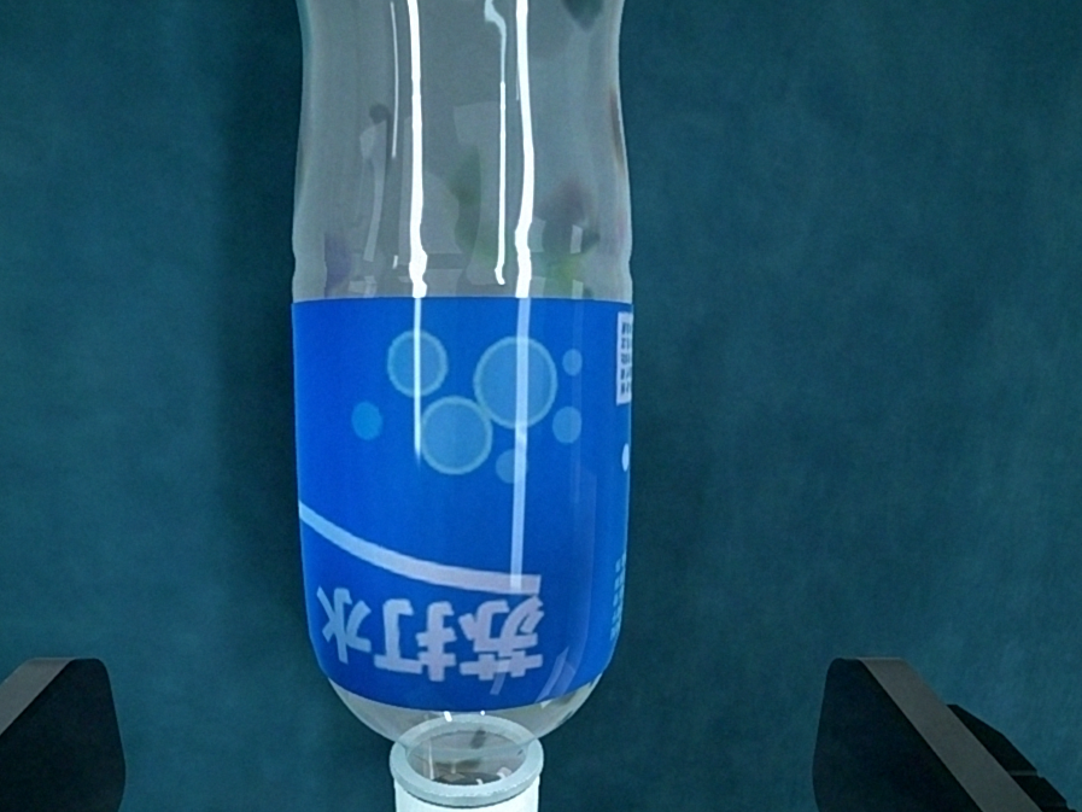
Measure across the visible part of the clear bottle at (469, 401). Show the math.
Real size ≈ 5.8 cm
Edge pixels: (295, 401), (630, 401)
Size in pixels = 630 - 295 = 335 px
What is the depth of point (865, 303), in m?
0.228
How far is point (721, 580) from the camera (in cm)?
22.1
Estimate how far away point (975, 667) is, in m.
0.272
